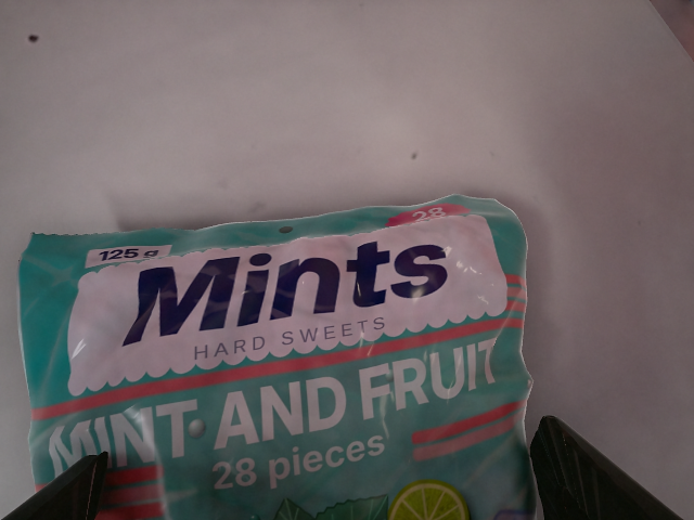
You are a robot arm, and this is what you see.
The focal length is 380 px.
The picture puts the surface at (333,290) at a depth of 9 cm.
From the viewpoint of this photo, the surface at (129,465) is 8 cm away.
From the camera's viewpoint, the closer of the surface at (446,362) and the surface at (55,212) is the surface at (446,362).
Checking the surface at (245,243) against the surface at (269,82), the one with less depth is the surface at (245,243).
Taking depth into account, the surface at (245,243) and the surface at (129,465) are 6 cm apart.
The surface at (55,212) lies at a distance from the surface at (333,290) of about 10 cm.
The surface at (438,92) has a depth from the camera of 14 cm.
